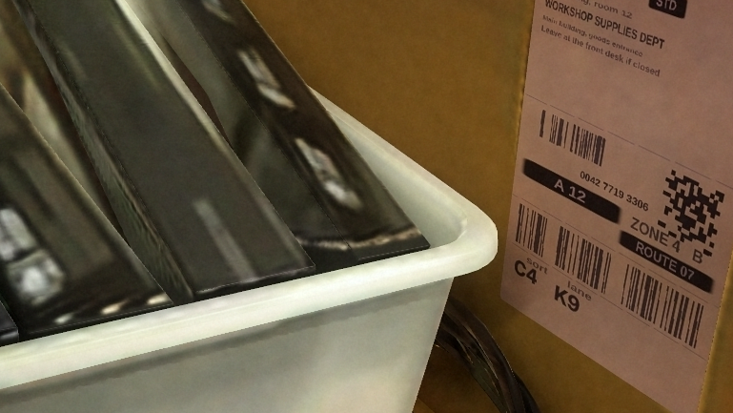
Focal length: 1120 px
- If you measured from the camera, how much farther would the surface at (x=376, y=137) be than the surface at (x=41, y=315) in mm?
- 114 millimetres
- Which of the surface at (x=570, y=278) and the surface at (x=720, y=89) is at the front, depth-wise?
- the surface at (x=720, y=89)
- What is the distance between the camera and the surface at (x=698, y=16) in mm?
- 349 millimetres
- So how far away from us is the surface at (x=338, y=246) in this picture in mm?
- 394 millimetres
- What's the distance from my viewpoint to the surface at (x=199, y=190) in mm?
- 380 millimetres
